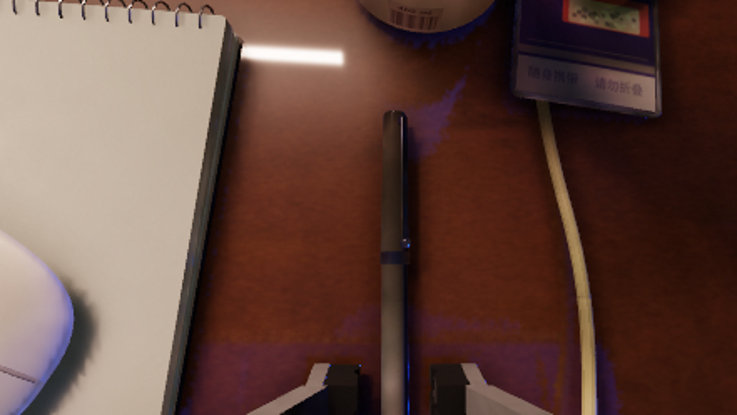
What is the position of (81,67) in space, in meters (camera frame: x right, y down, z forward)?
(-0.102, -0.050, 0.141)

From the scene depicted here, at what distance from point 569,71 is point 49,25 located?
19.3 centimetres

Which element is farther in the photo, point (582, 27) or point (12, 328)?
point (582, 27)

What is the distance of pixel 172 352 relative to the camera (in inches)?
5.08

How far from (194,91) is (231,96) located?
16 millimetres

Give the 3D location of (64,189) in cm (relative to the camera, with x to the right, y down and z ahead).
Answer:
(-10.1, -0.7, 13.6)

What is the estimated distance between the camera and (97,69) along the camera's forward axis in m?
0.141

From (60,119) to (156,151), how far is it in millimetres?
36

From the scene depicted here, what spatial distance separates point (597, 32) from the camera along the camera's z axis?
0.480 ft

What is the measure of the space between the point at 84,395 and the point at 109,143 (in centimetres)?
7.9

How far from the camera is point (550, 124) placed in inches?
5.59

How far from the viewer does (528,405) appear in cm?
10.1

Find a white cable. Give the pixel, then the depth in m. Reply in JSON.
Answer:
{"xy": [590, 395], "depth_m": 0.121}

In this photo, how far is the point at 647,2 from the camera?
0.150 m

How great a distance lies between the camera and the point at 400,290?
0.426 ft

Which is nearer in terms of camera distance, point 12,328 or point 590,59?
point 12,328

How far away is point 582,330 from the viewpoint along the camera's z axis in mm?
127

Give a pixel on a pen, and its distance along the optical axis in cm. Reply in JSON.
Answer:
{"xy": [396, 280], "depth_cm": 13.0}
